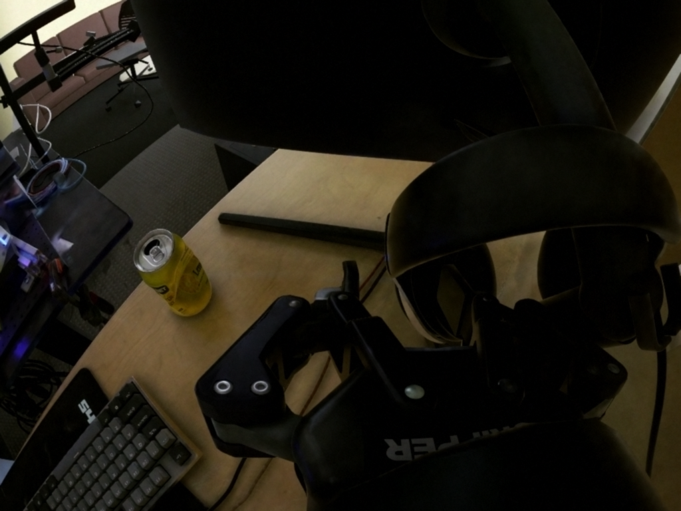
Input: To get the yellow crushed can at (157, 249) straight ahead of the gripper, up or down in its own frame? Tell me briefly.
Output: You'd move down.
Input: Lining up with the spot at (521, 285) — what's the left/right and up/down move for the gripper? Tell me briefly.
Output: You'd go 23.6 cm right and 12.1 cm down.
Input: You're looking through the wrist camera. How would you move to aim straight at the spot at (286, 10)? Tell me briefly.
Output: Approximately 7.5 cm left and 18.4 cm up.
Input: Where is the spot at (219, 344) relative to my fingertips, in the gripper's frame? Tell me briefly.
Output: It's 18.2 cm left, 16.2 cm down and 14.0 cm forward.
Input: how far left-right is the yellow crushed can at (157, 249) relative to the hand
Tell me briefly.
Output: It's 22.8 cm left.
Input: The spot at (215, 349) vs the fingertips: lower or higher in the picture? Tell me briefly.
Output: In the picture, the spot at (215, 349) appears lower than the fingertips.
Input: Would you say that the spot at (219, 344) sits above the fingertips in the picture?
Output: No.
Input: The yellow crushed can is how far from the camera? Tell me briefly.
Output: Looks like 30.2 cm.
